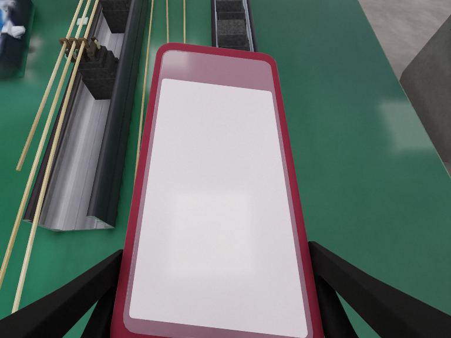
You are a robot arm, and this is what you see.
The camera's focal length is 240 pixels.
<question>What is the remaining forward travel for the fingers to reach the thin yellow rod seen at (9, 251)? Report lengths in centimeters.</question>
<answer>4.3</answer>
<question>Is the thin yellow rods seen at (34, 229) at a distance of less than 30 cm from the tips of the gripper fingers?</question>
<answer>yes</answer>
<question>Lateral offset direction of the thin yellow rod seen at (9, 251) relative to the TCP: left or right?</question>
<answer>left</answer>
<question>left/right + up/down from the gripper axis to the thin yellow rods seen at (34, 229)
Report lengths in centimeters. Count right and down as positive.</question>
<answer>-13.2, 2.6</answer>
